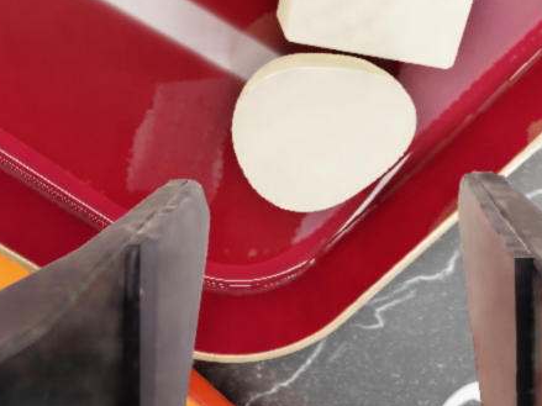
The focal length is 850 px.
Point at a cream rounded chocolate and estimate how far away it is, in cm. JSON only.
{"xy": [311, 117], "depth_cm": 16.7}
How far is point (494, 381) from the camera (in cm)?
12.0
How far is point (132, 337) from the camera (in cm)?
10.9
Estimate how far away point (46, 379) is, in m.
0.084
